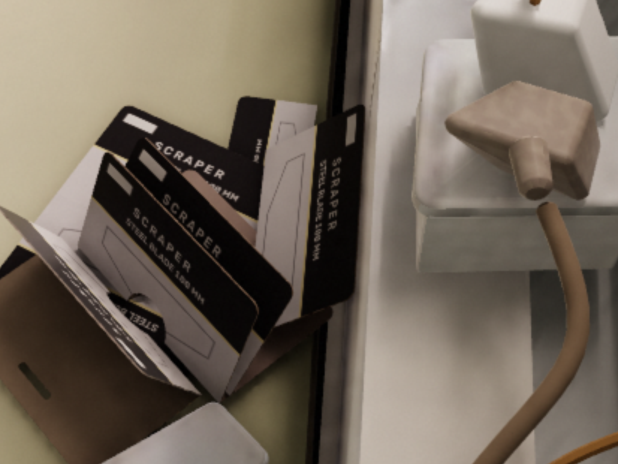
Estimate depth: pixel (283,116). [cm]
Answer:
Pixel (283,116) sits about 75 centimetres away.
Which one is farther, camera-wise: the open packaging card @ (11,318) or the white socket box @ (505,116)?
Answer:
Looks like the open packaging card.
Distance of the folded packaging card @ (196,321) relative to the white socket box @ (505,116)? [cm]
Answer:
I get 21 centimetres.
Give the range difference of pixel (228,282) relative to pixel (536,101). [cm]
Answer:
Pixel (228,282) is farther by 12 centimetres.
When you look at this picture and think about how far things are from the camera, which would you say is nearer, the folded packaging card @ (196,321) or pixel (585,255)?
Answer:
Pixel (585,255) is in front.
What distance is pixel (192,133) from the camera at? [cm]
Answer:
The depth is 73 centimetres.
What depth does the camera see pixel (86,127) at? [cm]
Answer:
The depth is 74 centimetres.
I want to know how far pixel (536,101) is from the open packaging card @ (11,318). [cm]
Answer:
I get 30 centimetres.
